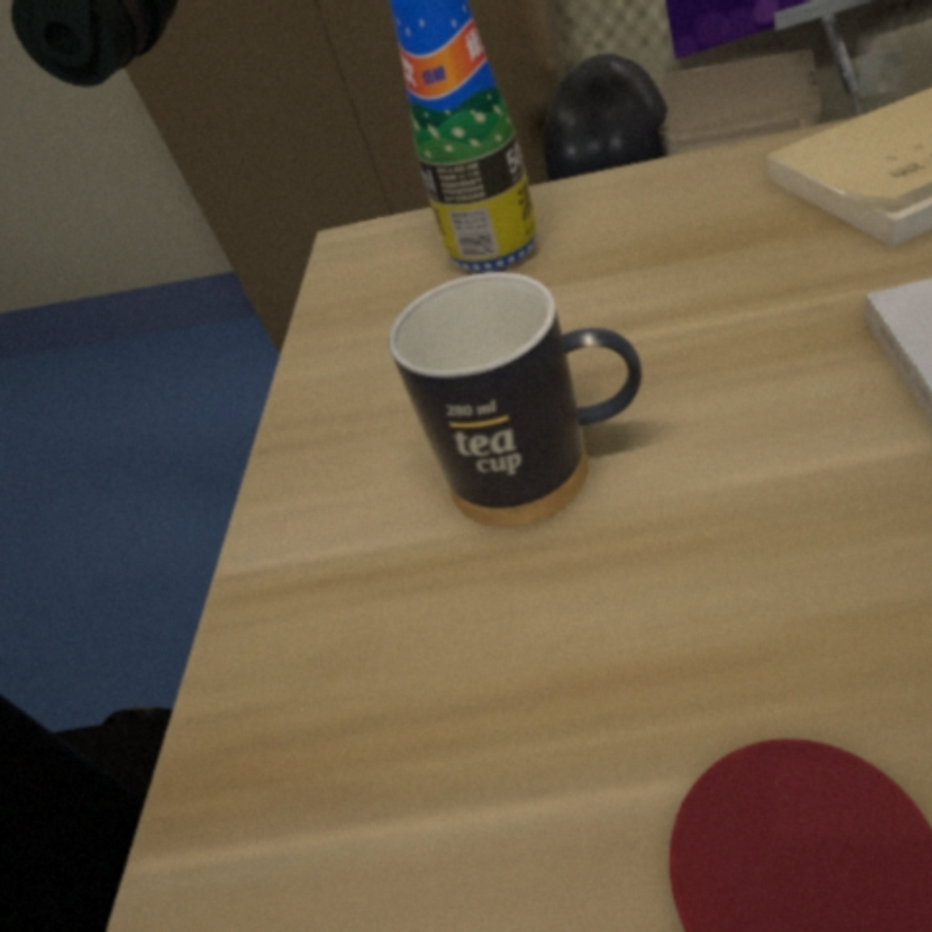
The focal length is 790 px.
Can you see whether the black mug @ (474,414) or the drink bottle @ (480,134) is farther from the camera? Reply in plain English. Looks like the drink bottle.
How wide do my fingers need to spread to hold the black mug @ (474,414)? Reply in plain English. Close to 10.5 centimeters.
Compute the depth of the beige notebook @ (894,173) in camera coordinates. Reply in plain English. The depth is 53.1 centimeters.
